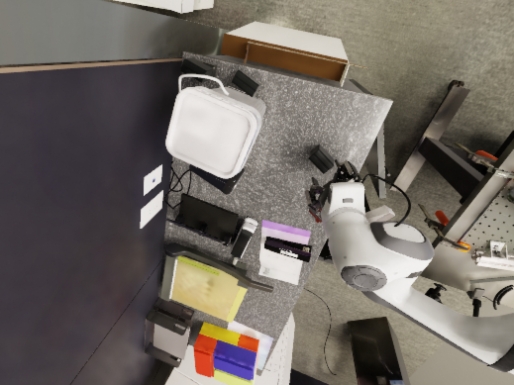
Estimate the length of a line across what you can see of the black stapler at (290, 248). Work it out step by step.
Actual span ≈ 16.5 cm
Edge pixels: (264, 242), (310, 254)
Span in the image = √((310 - 264)² + (254 - 242)²) = 48 px
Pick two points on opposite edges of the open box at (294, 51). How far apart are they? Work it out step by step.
Actual span ≈ 53.0 cm
Edge pixels: (224, 36), (368, 68)
Span in the image = √((368 - 224)² + (68 - 36)²) = 148 px
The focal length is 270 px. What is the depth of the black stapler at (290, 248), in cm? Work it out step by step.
Depth = focal length × actual span / span in the image = 270 × 16.5 / 48 = 92.8 cm
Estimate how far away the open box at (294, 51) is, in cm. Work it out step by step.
Depth = focal length × actual span / span in the image = 270 × 53.0 / 148 = 96.7 cm
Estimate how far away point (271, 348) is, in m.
1.273
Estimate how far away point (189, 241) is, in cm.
114.0
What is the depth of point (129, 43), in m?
0.576
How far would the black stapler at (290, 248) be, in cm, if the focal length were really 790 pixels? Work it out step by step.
Depth = focal length × actual span / span in the image = 790 × 16.5 / 48 = 271.6 cm
